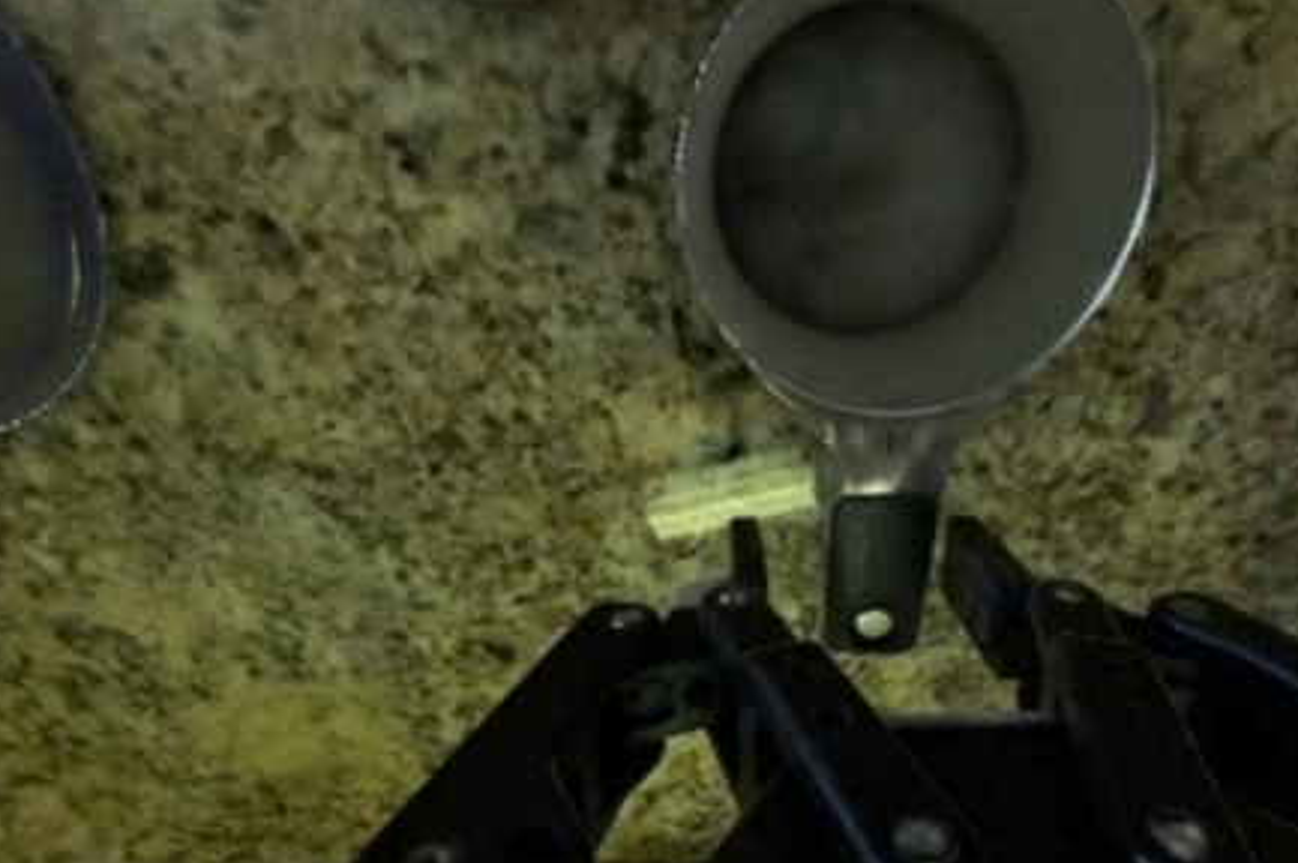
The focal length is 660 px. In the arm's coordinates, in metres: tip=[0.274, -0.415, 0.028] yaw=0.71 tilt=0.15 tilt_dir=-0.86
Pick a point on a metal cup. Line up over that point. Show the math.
Metal cup: pixel (843, 157)
Spot straight below the gripper: (828, 483)
Offset right in the picture ~ -0.003 m
Offset up in the picture ~ 0.090 m
Picture right, in the arm's axes = (cos(yaw), sin(yaw)) = (cos(0.71), sin(0.71)) = (0.758, 0.652)
Picture up, in the arm's axes = (-sin(yaw), cos(yaw)) = (-0.652, 0.758)
Move = offset right * picture right + offset up * picture up = -0.003 * (0.758, 0.652) + 0.090 * (-0.652, 0.758) = (-0.061, 0.066) m
Target = tip + move = (0.274, -0.415) + (-0.061, 0.066) = (0.213, -0.349) m
Distance to move = sqrt((-0.061)**2 + 0.066**2) = 0.090 m
Lined up before moving (within 0.02 m)? 0.090 >= 0.02, so no
